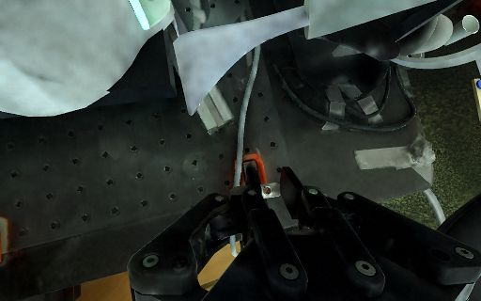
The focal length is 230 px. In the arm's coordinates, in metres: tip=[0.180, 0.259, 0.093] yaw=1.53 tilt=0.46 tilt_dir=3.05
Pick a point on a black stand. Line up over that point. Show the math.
Black stand: pixel (371, 74)
Spot straight below the gripper: (257, 178)
Offset right in the image ≈ 0.126 m
Offset up in the image ≈ 0.111 m
Image right, in the arm's axes = (cos(yaw), sin(yaw)) = (cos(1.53), sin(1.53)) = (0.041, 0.999)
Image up, in the arm's axes = (-sin(yaw), cos(yaw)) = (-0.999, 0.041)
Move = offset right · image right + offset up · image up = 0.126 · (0.041, 0.999) + 0.111 · (-0.999, 0.041) = (-0.106, 0.130) m
New position = tip + move = (0.180, 0.259) + (-0.106, 0.130) = (0.074, 0.389) m
Length of the move = √((-0.106)² + 0.130²) = 0.168 m
Lined up to begin with (within 0.02 m)? 0.168 ≥ 0.02, so no
